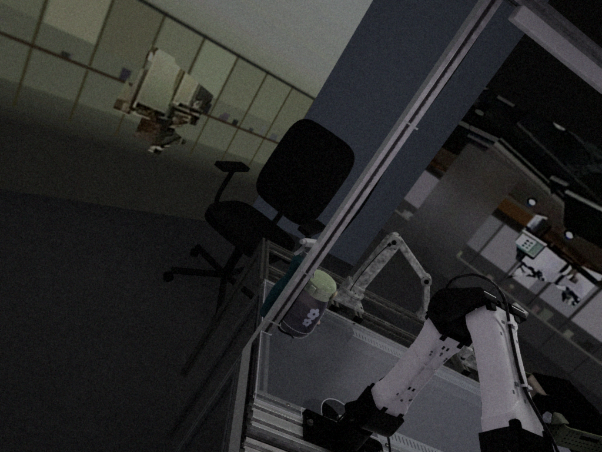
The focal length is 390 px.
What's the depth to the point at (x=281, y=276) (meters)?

1.32

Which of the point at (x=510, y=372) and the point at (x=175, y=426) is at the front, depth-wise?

point at (x=510, y=372)

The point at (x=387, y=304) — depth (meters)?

1.61

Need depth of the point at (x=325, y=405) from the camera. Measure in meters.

0.96

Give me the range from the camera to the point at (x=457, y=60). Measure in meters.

0.75

